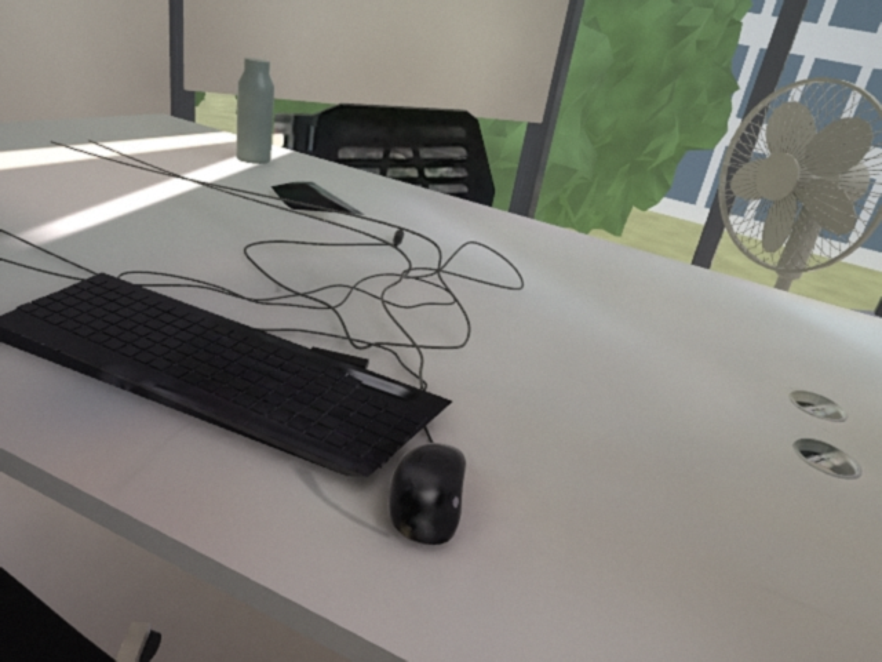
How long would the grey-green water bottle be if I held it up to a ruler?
200 millimetres.
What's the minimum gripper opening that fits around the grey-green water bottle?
68 millimetres.
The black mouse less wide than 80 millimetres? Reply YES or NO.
YES.
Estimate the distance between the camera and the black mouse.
504 millimetres.
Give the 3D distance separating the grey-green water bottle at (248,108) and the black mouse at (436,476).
1035 millimetres.
